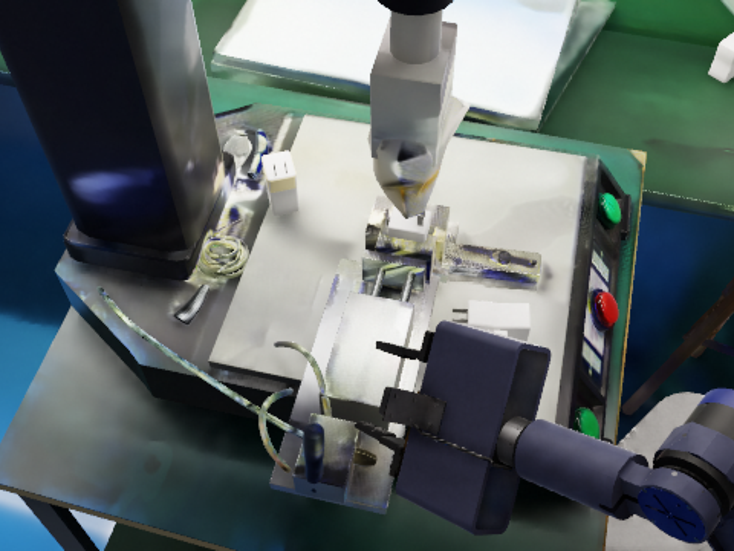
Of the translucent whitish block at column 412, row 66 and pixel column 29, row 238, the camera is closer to the translucent whitish block at column 412, row 66.
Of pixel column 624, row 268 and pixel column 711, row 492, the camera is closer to pixel column 711, row 492.
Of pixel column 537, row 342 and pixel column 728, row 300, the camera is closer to pixel column 537, row 342.
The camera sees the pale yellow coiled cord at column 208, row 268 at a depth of 100.3 cm.
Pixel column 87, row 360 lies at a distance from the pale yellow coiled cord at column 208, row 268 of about 18.8 cm.
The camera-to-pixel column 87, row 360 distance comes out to 103.8 cm.
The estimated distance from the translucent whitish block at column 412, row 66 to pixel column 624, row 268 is 48.6 cm.
